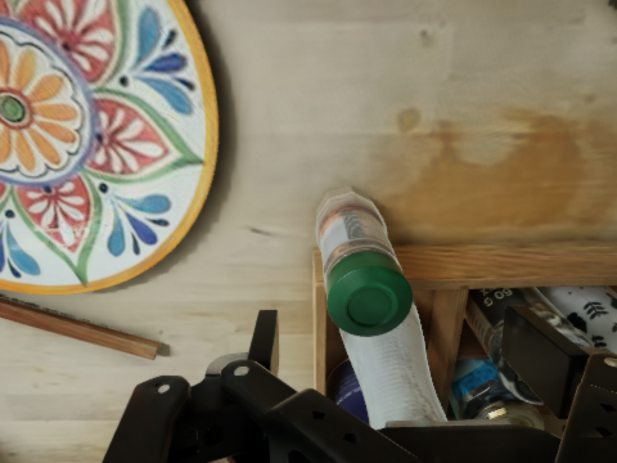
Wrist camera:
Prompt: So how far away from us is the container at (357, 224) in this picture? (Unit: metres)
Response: Roughly 0.227 metres from the viewpoint.

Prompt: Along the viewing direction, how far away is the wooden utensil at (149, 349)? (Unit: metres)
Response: The camera is 0.329 metres from the wooden utensil at (149, 349).

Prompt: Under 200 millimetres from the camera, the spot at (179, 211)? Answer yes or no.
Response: No

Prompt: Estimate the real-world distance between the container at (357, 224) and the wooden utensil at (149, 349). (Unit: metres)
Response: Close to 0.214 metres.

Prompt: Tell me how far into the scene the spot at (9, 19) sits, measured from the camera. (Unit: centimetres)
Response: Maybe 23.2 centimetres.

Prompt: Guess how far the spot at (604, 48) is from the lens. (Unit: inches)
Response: About 10.0 inches from the camera.

